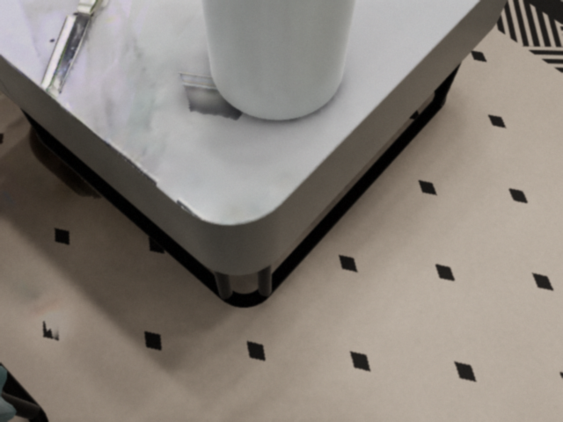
> Estimate the real-world distance between the spot at pixel (417, 130) and the spot at pixel (522, 129). I need it in cm.
Taking depth into account, the spot at pixel (417, 130) and the spot at pixel (522, 129) are 19.7cm apart.
> Estimate the real-world distance between the spot at pixel (282, 256) and the spot at pixel (359, 7). I need it in cm.
Taking depth into account, the spot at pixel (282, 256) and the spot at pixel (359, 7) are 39.8cm apart.
> Estimate the real-world distance between the spot at pixel (534, 18) and the spot at pixel (106, 201). I need it in cm.
Taking depth into account, the spot at pixel (534, 18) and the spot at pixel (106, 201) are 89.8cm apart.
> Would the spot at pixel (282, 256) be farther from the viewpoint than the spot at pixel (359, 7)? (yes/no)
Yes
> Checking: how far is the spot at pixel (417, 130) from my camera right now (cm)?
In camera coordinates, the spot at pixel (417, 130) has a depth of 97.3cm.
> the camera and the spot at pixel (534, 18) less than 150cm apart? (yes/no)
Yes
> What's the depth of the spot at pixel (522, 129) in this frame (cm)?
Seen from the camera, the spot at pixel (522, 129) lies at a depth of 100.2cm.
